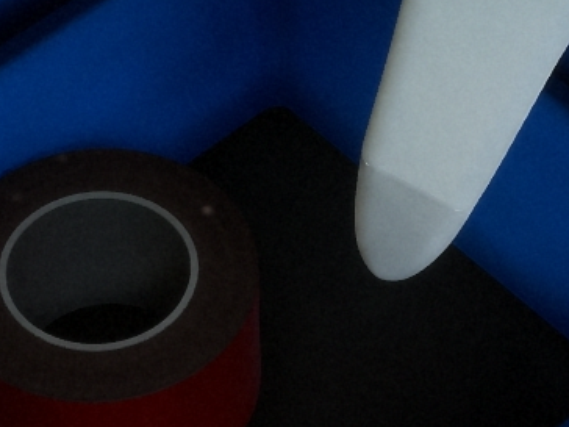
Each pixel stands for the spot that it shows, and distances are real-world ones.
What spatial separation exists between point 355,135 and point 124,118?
1.46 inches

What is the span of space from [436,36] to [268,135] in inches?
5.41

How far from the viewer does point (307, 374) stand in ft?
1.401

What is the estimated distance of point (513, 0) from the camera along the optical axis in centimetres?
31.3

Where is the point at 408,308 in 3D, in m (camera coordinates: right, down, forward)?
(0.018, 0.014, 0.434)

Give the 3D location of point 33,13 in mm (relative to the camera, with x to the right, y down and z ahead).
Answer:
(-35, -28, 411)

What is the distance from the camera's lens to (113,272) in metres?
0.429

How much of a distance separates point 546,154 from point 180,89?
0.060m

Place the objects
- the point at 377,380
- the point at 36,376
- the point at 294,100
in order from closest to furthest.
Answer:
the point at 36,376 → the point at 377,380 → the point at 294,100

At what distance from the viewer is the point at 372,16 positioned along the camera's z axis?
16.92 inches

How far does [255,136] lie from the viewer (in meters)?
0.455

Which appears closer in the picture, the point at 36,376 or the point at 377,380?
the point at 36,376

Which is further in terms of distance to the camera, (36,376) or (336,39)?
(336,39)

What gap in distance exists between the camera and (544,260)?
1.399ft

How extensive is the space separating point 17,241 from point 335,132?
0.063 meters

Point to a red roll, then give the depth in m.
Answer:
(118, 426), 0.399 m

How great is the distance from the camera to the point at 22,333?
0.401 m

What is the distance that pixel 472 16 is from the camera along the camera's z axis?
316 mm
